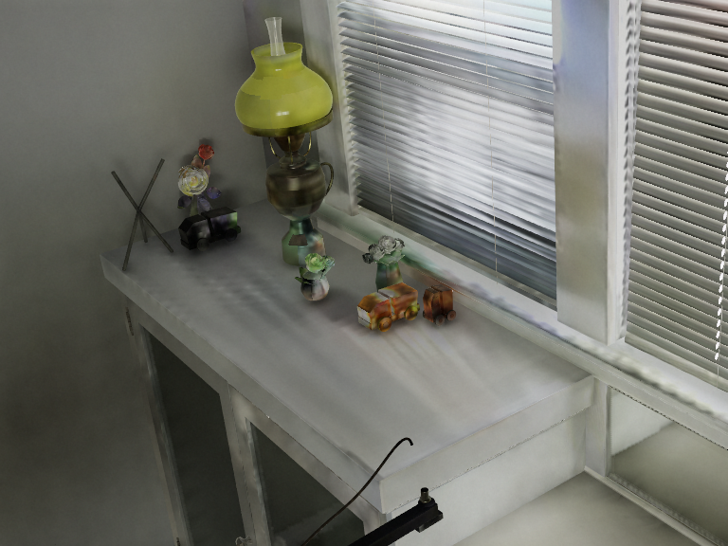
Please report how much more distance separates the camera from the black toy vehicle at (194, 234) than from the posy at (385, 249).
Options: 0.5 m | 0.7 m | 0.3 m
0.3 m
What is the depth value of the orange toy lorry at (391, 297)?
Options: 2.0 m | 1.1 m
2.0 m
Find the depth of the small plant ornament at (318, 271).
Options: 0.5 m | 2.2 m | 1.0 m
2.2 m
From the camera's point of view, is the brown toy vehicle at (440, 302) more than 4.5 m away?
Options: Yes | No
No
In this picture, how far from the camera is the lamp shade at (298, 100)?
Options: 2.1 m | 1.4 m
2.1 m
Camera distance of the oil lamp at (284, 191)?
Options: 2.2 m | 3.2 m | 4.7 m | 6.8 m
2.2 m
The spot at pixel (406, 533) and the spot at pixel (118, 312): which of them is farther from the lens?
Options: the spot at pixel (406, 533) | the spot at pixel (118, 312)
the spot at pixel (118, 312)
